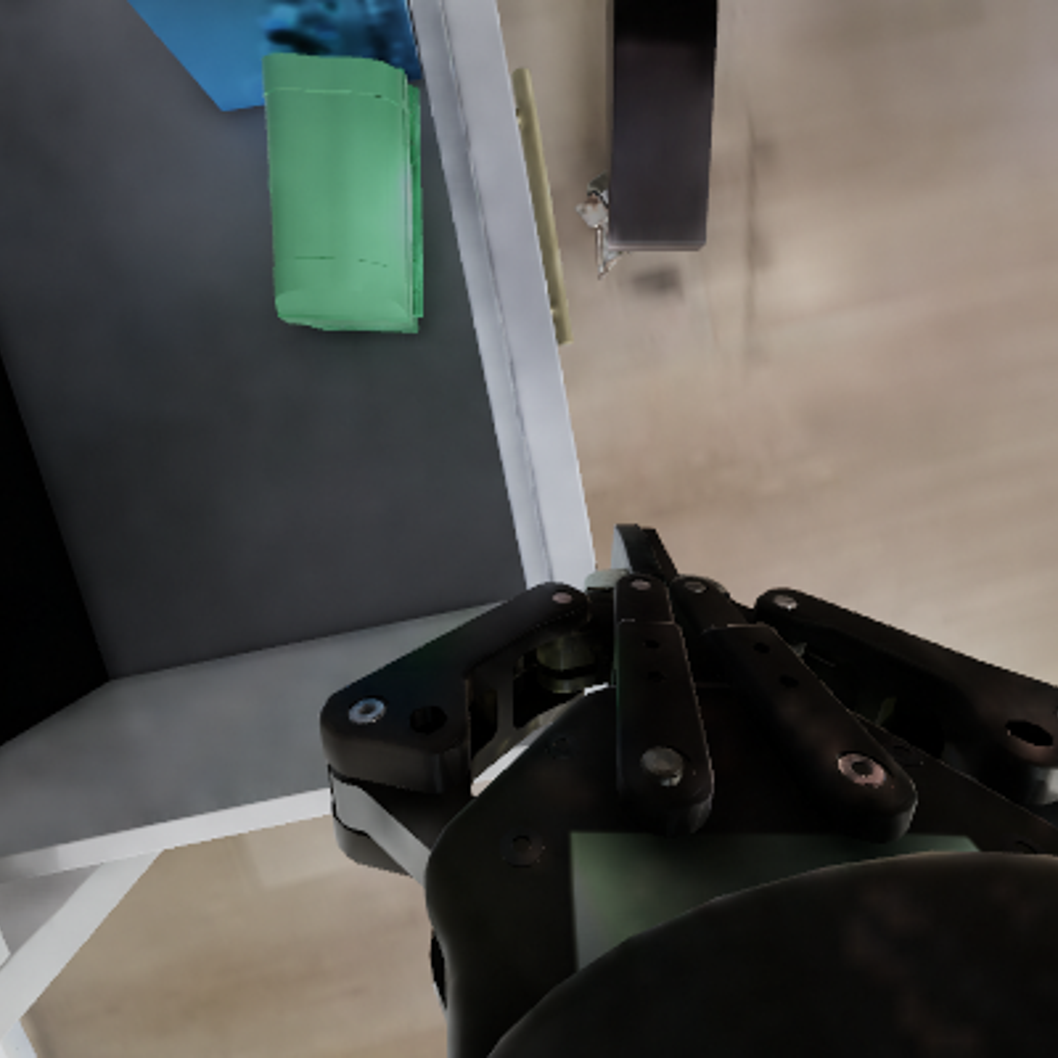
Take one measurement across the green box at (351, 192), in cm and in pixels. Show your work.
Physical span ≈ 8.5 cm
Opposite edges: (269, 194), (420, 191)
Apparent span = √((420 - 269)² + (194 - 191)²) = 151 px
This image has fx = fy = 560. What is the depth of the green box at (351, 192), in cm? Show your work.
Distance from the camera = focal length × physical span / apparent span = 560 × 8.5 / 151 = 31.5 cm
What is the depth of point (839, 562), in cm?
59.9
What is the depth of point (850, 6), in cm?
51.5
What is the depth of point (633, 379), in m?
0.554
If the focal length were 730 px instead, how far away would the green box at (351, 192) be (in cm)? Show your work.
Distance from the camera = focal length × physical span / apparent span = 730 × 8.5 / 151 = 41.1 cm
